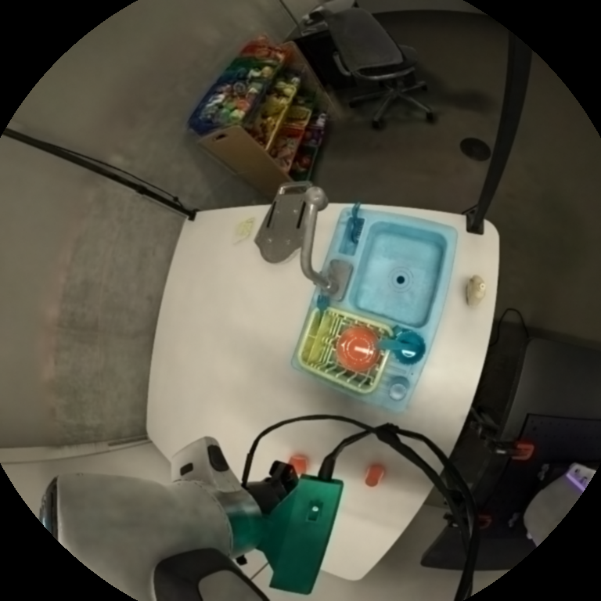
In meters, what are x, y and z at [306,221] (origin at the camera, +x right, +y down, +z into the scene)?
(0.009, -0.117, 0.334)

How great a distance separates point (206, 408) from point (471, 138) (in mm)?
2065

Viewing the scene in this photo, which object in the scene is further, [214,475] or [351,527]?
[351,527]

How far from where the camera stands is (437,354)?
0.454 metres

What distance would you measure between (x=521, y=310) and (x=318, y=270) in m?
1.066

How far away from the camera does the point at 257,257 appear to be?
734mm

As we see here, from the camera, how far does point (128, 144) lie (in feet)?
2.116

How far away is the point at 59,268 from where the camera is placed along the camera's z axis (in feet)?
1.750

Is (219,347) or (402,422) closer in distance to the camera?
(402,422)

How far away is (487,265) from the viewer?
1.384ft

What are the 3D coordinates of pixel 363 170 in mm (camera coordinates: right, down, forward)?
(404, -831, 1318)

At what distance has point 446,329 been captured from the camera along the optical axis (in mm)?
453

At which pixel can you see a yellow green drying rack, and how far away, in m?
[317,338], 0.487 m

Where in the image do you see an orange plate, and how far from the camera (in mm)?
[354, 345], 499 mm

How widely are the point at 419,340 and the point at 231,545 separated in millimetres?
404

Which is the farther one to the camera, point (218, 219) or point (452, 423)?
point (218, 219)

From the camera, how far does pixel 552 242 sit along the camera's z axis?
2.351 feet

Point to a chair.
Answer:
(364, 43)

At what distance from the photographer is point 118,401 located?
2.680 ft

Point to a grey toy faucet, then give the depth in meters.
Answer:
(334, 278), 0.477 meters

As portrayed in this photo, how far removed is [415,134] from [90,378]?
226.7cm
